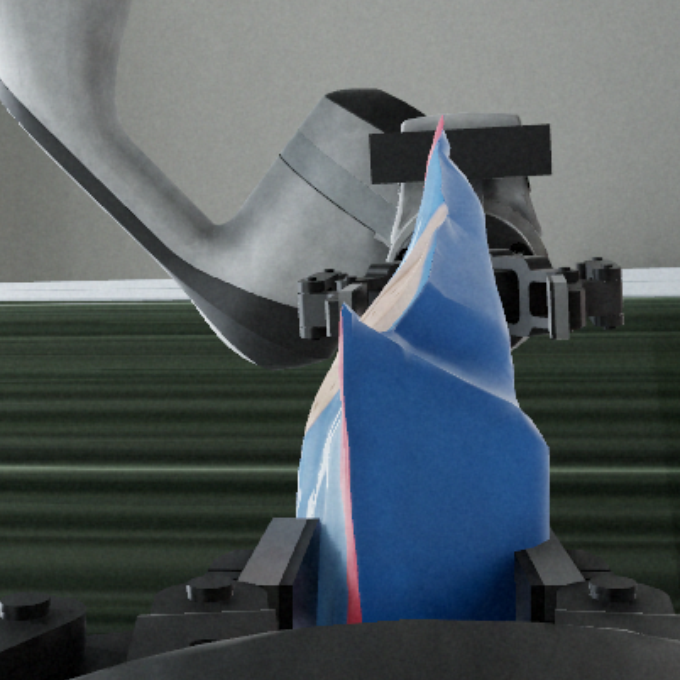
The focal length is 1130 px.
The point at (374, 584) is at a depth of 13.3 centimetres.
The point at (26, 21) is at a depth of 62.6 centimetres.
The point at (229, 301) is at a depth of 66.3 centimetres.
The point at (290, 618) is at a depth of 13.1 centimetres.
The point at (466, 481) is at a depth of 14.2 centimetres.
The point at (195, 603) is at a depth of 12.1 centimetres.
